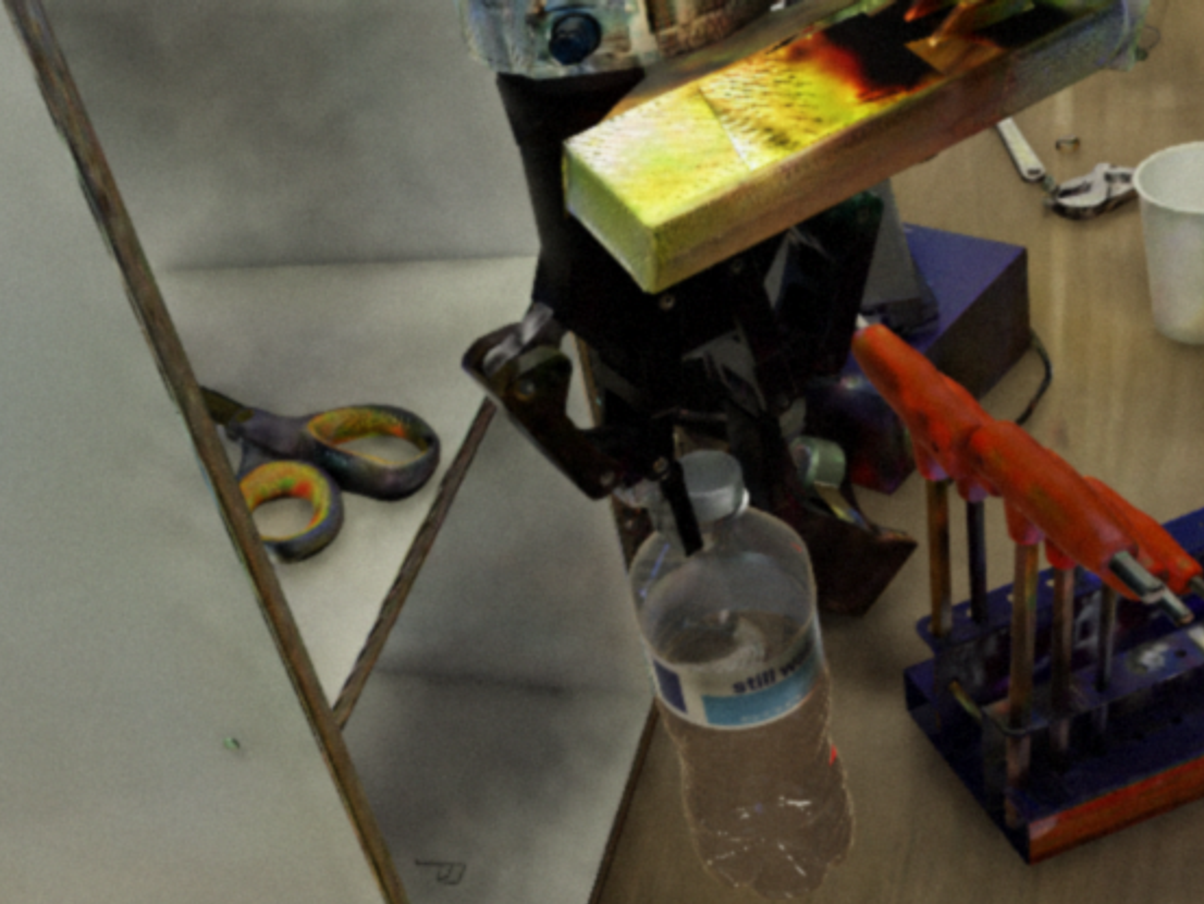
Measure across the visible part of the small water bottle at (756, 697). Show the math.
Physical span ~ 6.1 cm
Edges: (664, 722), (829, 679)
Apparent span = sqrt((829 - 664)**2 + (722 - 679)**2) = 171 px
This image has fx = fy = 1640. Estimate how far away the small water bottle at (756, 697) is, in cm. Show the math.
Distance = focal length * physical span / apparent span = 1640 * 6.1 / 171 = 58.5 cm
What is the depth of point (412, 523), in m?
0.64
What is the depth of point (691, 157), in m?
0.37
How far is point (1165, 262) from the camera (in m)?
1.05
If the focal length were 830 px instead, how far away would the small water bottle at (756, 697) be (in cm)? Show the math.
Distance = focal length * physical span / apparent span = 830 * 6.1 / 171 = 29.6 cm
